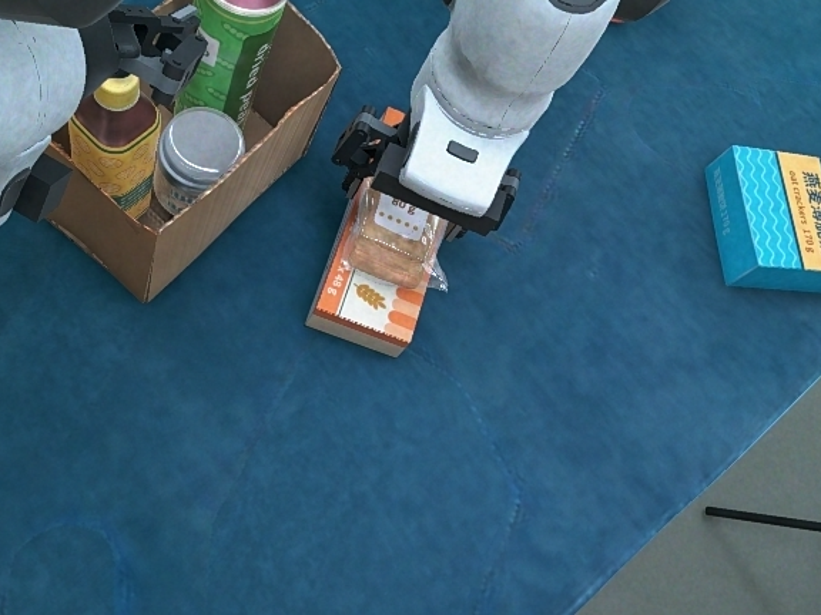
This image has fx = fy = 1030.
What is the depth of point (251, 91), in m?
0.87
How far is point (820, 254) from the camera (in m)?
1.02
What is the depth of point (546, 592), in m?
0.87
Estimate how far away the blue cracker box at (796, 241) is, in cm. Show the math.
Real size ≈ 14.1 cm
Edges: (793, 290), (803, 155)
Size in pixels = √((803 − 793)² + (290 − 155)²) = 135 px
Distance = focal length × real size / size in pixels = 1030 × 14.1 / 135 = 107.6 cm
